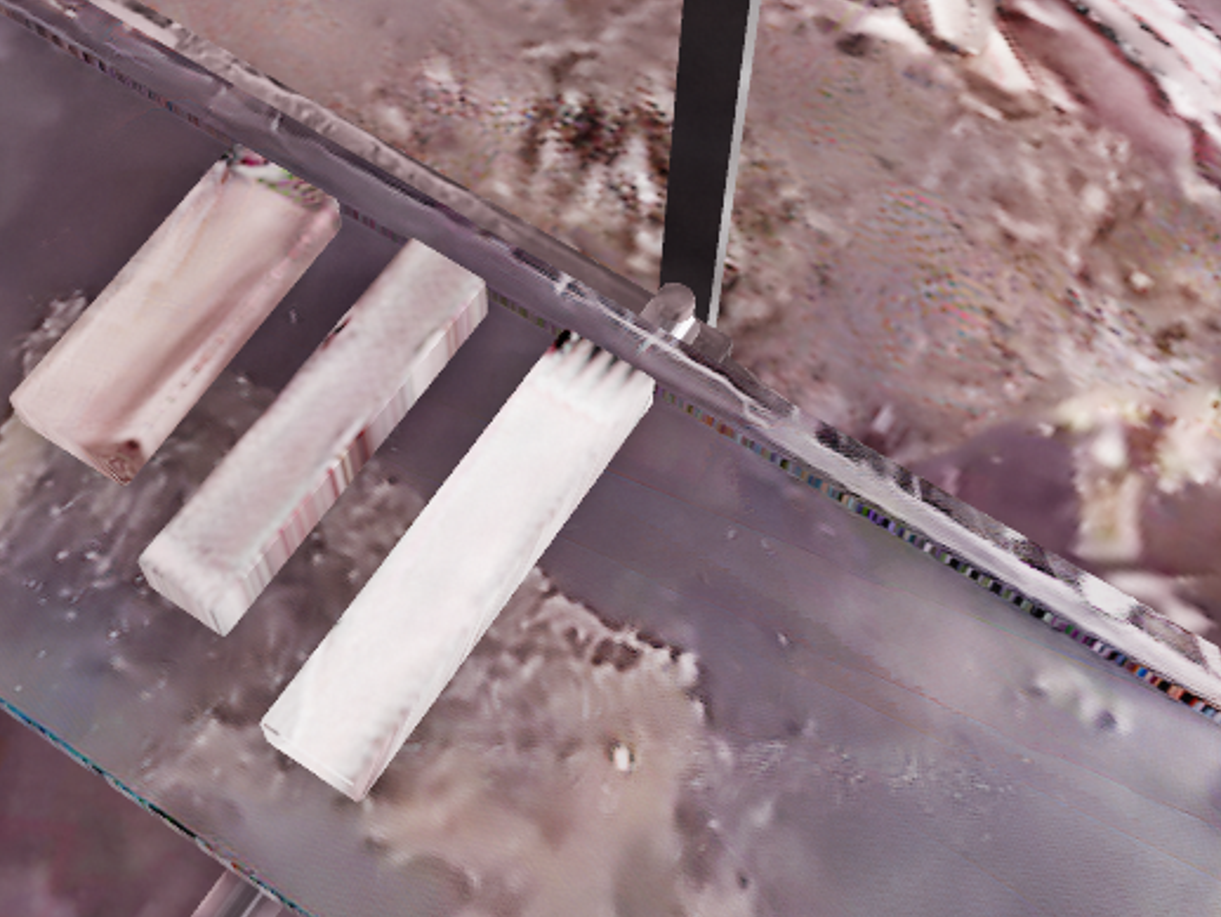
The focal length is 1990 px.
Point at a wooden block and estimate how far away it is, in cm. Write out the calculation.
Position in the image: (243, 246)
Edge pixels: (62, 447), (290, 174)
Size in pixels = sqrt((290 - 62)^2 + (447 - 174)^2) = 356 px
Actual size: about 17.1 cm
Distance = focal length * actual size / size in pixels = 1990 * 17.1 / 356 = 95.6 cm
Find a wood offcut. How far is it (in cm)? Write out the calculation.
Position in the image: (444, 305)
Edge pixels: (177, 603), (454, 264)
Size in pixels = sqrt((454 - 177)^2 + (603 - 264)^2) = 438 px
Actual size: about 20.2 cm
Distance = focal length * actual size / size in pixels = 1990 * 20.2 / 438 = 91.8 cm
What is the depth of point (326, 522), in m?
0.903
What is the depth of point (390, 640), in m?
0.851
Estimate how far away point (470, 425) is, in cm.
92.7
